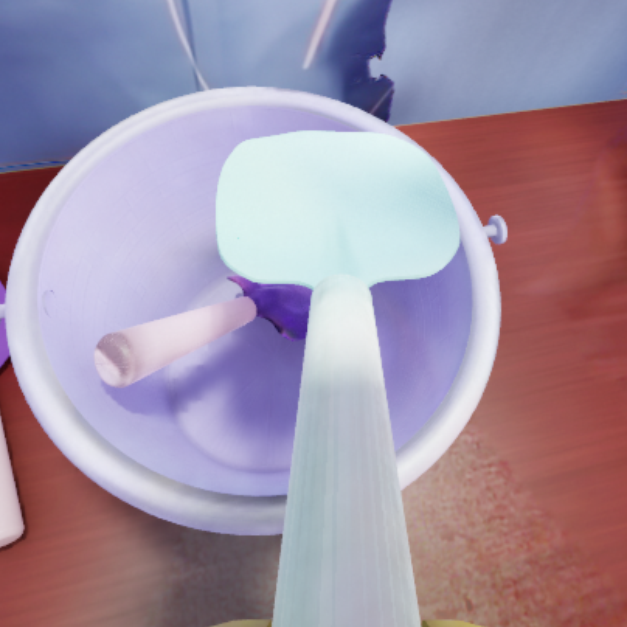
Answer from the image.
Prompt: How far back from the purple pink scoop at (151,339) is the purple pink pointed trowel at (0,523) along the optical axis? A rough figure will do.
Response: 9 centimetres

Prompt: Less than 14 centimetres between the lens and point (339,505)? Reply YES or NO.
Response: YES

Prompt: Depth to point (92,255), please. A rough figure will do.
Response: 25 centimetres

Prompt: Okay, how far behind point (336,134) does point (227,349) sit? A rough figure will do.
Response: 19 centimetres

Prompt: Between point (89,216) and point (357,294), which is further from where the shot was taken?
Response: Point (89,216)

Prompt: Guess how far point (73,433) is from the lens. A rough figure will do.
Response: 19 centimetres

